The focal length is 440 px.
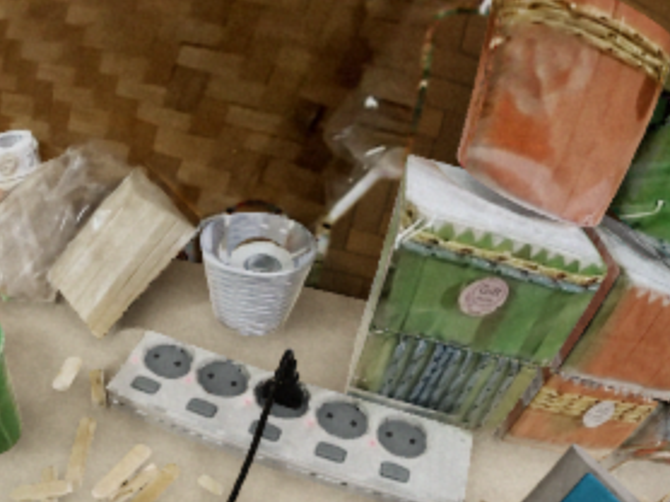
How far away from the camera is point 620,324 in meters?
0.234

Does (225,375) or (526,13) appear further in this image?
(225,375)

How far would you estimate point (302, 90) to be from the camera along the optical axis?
325mm

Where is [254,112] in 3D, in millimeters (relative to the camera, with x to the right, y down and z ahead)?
(-61, -112, 336)

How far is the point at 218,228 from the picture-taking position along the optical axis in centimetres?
35.2

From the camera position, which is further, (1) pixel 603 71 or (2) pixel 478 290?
(2) pixel 478 290

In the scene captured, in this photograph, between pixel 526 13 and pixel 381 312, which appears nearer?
pixel 526 13

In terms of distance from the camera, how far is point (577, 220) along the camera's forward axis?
214mm

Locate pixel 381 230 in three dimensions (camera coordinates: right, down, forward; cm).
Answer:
(4.1, -1.8, 38.4)

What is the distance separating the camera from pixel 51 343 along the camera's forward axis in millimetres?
289

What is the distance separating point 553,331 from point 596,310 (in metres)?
0.031

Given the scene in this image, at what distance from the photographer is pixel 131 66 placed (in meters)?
0.317

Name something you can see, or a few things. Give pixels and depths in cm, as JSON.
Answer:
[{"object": "beige rectangular block", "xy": [116, 264], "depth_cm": 31.7}, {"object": "clear bag", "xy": [44, 220], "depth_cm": 30.6}, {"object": "green gift box", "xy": [473, 302], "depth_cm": 23.9}, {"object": "white woven basket", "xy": [256, 310], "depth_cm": 32.6}, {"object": "white power strip", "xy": [367, 457], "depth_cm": 25.0}, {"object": "wide orange pot", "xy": [543, 121], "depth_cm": 19.3}]

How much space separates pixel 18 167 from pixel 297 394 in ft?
0.961

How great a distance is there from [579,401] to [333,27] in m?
0.321

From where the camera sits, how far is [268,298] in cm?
32.0

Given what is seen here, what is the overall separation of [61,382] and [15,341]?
6.8cm

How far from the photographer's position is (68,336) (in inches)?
11.82
